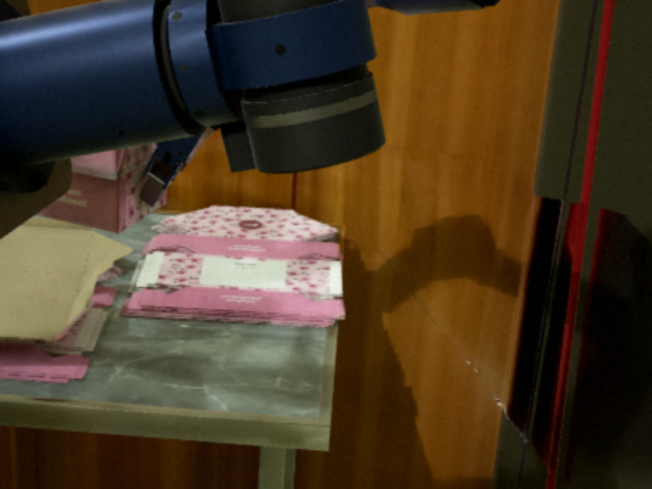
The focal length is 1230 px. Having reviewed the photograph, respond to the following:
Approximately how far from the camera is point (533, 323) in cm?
203.9

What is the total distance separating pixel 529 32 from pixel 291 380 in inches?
28.93

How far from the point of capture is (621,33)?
6.068 feet

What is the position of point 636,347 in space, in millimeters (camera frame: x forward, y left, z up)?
(2049, -522, -173)

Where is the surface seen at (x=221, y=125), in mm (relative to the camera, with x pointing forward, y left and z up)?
(776, 66, 75)

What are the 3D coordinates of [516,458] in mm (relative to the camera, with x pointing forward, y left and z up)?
(2139, -334, -374)

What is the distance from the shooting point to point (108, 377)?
4.838 ft

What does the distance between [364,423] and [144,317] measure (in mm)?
679

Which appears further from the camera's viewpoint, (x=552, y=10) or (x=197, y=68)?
(x=552, y=10)

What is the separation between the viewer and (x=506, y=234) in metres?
2.035

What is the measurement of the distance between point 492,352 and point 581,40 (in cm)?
57.0

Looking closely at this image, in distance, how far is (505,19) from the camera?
189.7 cm

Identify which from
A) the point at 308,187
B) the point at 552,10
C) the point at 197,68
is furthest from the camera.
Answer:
the point at 308,187

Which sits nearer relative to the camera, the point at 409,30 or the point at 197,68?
the point at 197,68

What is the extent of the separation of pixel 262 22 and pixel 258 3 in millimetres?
12

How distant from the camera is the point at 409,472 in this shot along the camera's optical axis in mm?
2222

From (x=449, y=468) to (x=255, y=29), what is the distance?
1.613 meters

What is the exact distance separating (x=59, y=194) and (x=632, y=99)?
123.0 cm

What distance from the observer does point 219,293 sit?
168.1 cm

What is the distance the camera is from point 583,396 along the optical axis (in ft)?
6.849

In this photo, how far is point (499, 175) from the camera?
1.996 metres

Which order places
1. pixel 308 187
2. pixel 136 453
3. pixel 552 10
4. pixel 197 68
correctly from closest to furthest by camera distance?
pixel 197 68
pixel 552 10
pixel 308 187
pixel 136 453

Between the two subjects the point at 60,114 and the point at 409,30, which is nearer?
the point at 60,114
